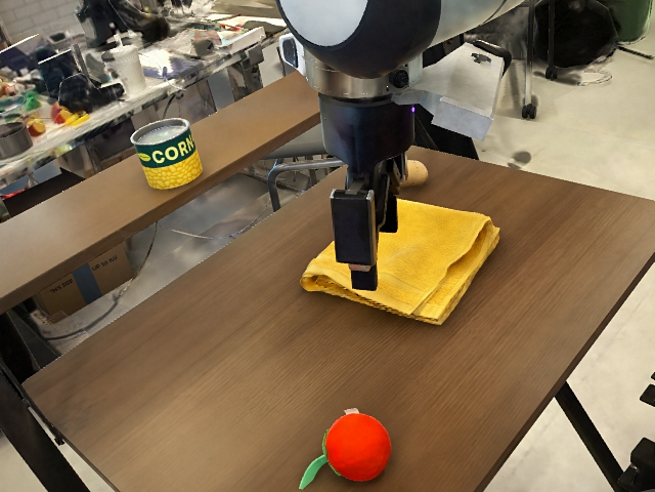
Hey, which is nearer the camera, the red plushie at (370, 444) or the point at (578, 160)?
red plushie at (370, 444)
Estimate the distance between the camera and the point at (11, 450). Answer in cm.
156.1
What margin of depth does the point at (302, 255) have over the point at (30, 432), in cm?
13.2
Give me the depth of the point at (291, 150). Answer in cm.
159.4
depth from camera for the point at (86, 342)
Answer in cm.
71.6
Tell me the distance between the camera and the point at (567, 194). Answer in cm.
80.0
